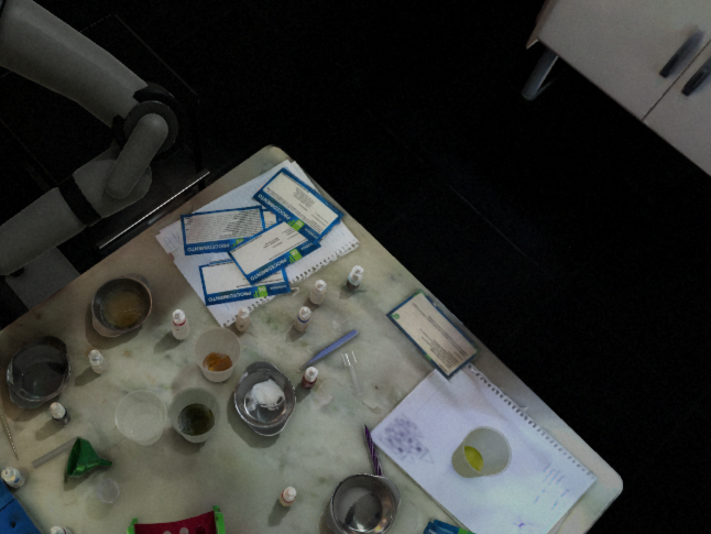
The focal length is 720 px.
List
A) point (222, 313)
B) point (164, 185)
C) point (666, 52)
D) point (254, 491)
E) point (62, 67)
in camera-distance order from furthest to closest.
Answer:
point (164, 185)
point (666, 52)
point (222, 313)
point (254, 491)
point (62, 67)

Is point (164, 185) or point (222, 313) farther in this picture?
point (164, 185)

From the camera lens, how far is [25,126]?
157.1cm

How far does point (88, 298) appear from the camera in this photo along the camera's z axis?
43.00 inches

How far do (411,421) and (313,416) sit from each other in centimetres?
14.9

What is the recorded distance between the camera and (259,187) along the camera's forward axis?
4.043 feet

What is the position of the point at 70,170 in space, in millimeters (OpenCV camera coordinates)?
(-638, -216, 1542)

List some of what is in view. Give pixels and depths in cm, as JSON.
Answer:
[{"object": "steel bowl", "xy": [369, 516], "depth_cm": 102.8}, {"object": "instruction card", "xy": [294, 206], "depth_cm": 122.5}, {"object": "white paper sheet", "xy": [525, 497], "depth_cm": 108.2}]

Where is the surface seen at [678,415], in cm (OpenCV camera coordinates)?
(87.8, 41.1, 208.0)

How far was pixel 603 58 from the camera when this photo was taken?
82.88 inches

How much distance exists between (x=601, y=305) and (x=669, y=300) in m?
0.215

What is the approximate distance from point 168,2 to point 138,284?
1656 millimetres

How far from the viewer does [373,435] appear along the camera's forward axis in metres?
1.080

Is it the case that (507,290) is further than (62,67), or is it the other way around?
(507,290)

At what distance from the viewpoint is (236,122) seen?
225.3 centimetres

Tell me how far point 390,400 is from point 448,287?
3.441 feet

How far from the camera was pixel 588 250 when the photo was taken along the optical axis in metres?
2.268

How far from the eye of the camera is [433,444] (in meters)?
1.091
